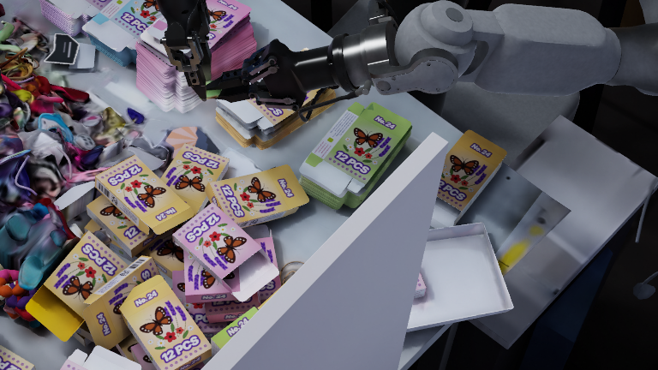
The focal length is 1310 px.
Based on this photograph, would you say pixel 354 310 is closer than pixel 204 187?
Yes

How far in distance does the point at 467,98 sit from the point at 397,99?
65.2 cm

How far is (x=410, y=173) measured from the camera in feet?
3.667

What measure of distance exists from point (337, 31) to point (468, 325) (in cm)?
82.7

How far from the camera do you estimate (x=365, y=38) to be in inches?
60.52

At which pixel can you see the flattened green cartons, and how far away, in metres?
(355, 138), 1.720 metres

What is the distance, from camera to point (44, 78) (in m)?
1.732

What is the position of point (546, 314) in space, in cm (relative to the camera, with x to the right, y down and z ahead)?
(31.4, 18.8, 189.1)

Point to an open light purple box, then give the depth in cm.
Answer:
[206, 239], 156.6 cm

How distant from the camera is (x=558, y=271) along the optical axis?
1.910 metres

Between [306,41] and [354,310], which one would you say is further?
[306,41]

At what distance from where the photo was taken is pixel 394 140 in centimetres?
172.2

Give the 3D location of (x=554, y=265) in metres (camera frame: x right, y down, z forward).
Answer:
(0.331, 0.119, 1.916)

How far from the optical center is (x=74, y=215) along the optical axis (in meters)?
1.683

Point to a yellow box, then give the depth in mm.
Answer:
[241, 196], 1672 mm

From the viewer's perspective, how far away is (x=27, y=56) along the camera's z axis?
176.8 centimetres

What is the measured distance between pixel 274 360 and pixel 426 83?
1.723 feet

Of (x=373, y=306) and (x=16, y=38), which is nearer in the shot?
(x=373, y=306)

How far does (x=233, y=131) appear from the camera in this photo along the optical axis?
1767mm

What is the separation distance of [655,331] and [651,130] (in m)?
0.483
